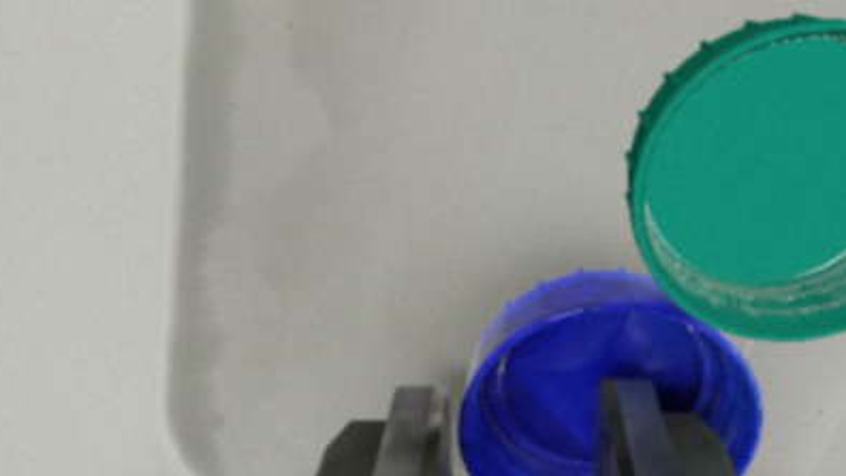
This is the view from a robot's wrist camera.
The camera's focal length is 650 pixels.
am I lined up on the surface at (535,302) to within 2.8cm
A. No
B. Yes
B. Yes
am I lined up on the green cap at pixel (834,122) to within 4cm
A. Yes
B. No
B. No
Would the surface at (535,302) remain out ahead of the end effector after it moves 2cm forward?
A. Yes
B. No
B. No
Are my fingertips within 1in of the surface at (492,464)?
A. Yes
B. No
A. Yes
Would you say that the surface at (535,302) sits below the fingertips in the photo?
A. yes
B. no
B. no
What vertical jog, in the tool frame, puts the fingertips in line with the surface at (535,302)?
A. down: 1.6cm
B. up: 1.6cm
B. up: 1.6cm
